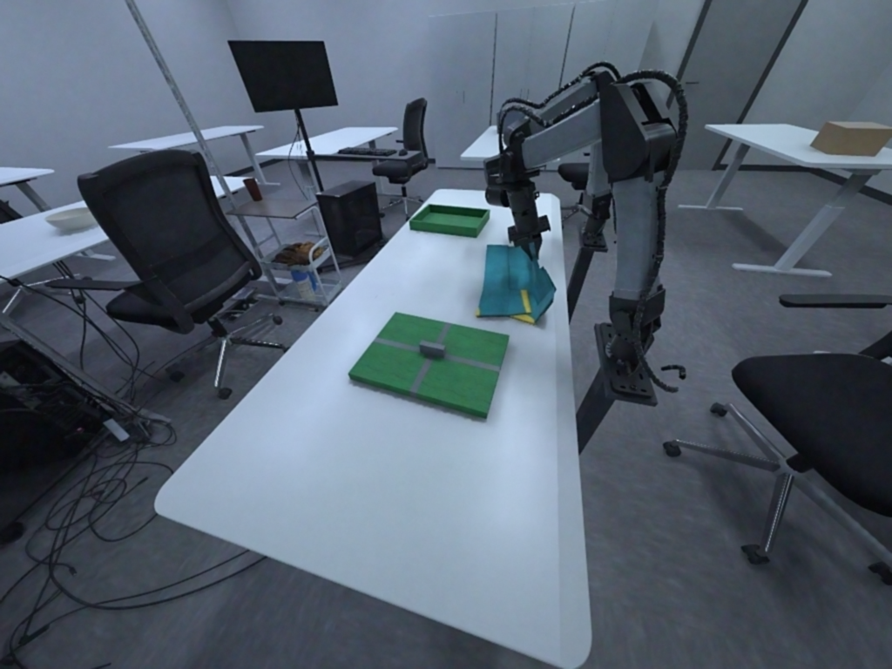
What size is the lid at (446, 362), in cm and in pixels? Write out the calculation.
Actual span ≈ 29.6 cm
Edges: (372, 341), (498, 377)
Span in the image = √((498 - 372)² + (377 - 341)²) = 131 px
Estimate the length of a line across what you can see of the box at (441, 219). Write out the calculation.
Actual span ≈ 30.3 cm
Edges: (412, 217), (486, 223)
Span in the image = √((486 - 412)² + (223 - 217)²) = 74 px
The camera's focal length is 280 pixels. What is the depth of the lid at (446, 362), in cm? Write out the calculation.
Depth = focal length · actual span / span in the image = 280 · 29.6 / 131 = 63.3 cm
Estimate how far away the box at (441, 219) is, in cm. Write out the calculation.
Depth = focal length · actual span / span in the image = 280 · 30.3 / 74 = 114.6 cm
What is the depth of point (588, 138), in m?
0.47
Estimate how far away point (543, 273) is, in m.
0.74
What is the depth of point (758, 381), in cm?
87.0
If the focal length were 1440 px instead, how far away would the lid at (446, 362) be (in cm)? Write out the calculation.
Depth = focal length · actual span / span in the image = 1440 · 29.6 / 131 = 325.4 cm
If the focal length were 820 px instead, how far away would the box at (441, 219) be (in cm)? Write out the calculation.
Depth = focal length · actual span / span in the image = 820 · 30.3 / 74 = 335.8 cm
